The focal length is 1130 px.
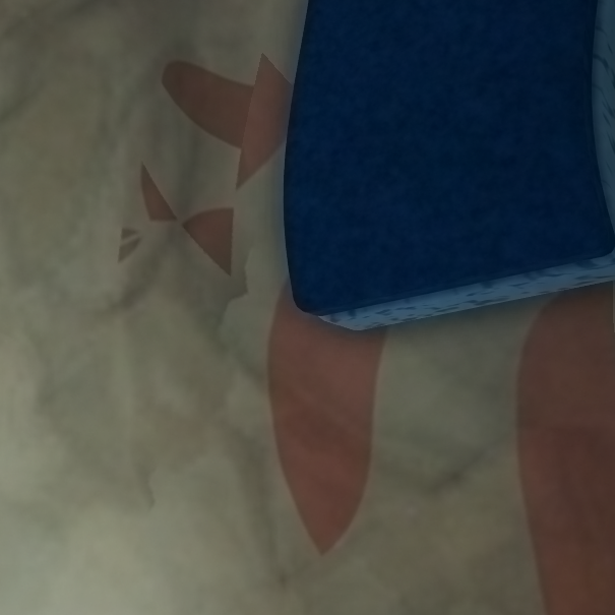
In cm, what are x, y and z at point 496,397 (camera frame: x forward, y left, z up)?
(23.3, -3.9, -1.9)

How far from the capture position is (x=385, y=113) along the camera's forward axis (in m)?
0.209

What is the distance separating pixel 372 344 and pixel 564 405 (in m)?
0.042

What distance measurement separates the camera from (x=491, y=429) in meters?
0.232

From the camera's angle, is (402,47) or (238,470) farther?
(238,470)

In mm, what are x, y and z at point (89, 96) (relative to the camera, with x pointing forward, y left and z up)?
(244, 47, 45)

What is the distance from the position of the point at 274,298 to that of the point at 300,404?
0.95 inches

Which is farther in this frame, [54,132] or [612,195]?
[54,132]

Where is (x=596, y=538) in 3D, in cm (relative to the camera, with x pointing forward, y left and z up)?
(21.2, -5.4, -4.4)

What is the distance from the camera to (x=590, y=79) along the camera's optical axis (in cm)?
19.0

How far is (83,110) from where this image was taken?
24.4cm

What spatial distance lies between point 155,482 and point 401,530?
50mm

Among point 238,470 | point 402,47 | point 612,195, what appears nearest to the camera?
point 612,195

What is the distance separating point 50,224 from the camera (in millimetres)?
238

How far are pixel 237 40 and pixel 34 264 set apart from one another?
0.068 metres

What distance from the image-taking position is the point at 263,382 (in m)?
0.246

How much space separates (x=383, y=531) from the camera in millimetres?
226

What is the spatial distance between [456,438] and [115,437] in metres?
0.070

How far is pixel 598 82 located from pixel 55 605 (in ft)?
0.412

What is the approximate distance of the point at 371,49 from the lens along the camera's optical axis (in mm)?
214

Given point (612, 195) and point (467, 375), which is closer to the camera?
point (612, 195)

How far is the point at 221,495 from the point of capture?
0.744 feet

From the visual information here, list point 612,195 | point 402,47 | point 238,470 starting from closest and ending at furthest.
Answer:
point 612,195 < point 402,47 < point 238,470
